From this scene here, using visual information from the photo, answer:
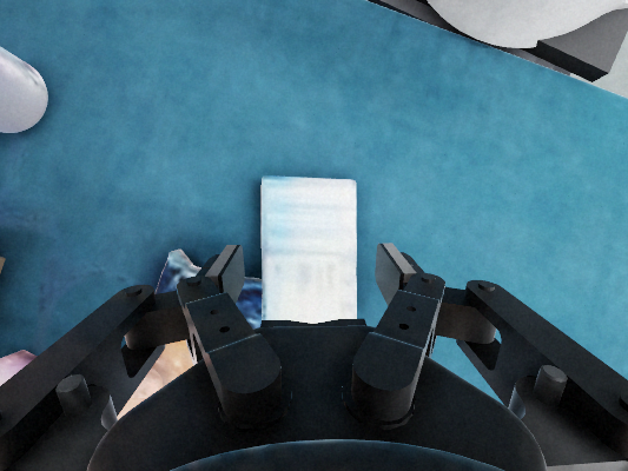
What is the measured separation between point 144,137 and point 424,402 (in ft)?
0.662

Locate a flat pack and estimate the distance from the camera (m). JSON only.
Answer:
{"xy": [321, 212], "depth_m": 0.168}

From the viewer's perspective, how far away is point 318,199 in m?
0.168

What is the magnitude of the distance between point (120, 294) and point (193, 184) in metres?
0.100

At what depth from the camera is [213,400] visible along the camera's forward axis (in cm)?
6.1

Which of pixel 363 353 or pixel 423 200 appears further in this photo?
pixel 423 200

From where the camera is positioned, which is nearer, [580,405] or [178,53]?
[580,405]

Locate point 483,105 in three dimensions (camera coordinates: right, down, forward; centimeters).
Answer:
(10.8, -8.3, 18.8)

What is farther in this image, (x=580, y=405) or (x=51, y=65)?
(x=51, y=65)

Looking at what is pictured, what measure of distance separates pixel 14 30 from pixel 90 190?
0.110 meters

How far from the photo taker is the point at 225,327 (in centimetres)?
7.5

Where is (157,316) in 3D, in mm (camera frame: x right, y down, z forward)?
(-53, 27, 99)

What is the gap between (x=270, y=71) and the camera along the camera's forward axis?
185 millimetres

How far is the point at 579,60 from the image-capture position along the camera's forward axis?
7.15 inches

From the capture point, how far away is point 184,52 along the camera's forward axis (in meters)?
0.184

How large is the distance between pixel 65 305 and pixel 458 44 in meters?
0.296

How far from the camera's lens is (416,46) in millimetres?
188

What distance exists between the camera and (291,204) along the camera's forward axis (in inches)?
6.59
